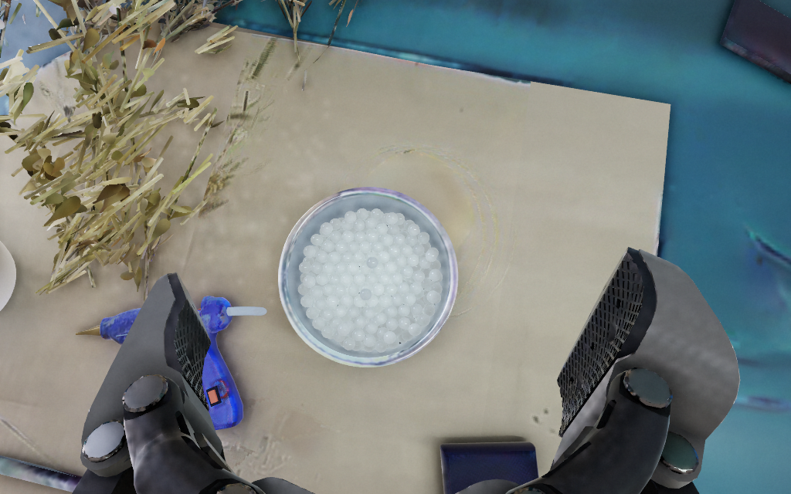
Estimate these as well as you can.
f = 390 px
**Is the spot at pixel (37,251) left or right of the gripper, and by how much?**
Left by 12.3 inches.

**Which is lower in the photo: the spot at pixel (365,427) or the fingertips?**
The spot at pixel (365,427).

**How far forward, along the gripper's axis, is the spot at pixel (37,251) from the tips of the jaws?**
Approx. 5.8 inches.

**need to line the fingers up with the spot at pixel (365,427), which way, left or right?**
Left.

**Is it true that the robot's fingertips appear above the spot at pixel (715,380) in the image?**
Yes.

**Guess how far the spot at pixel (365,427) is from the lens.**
Approx. 12.2 inches.

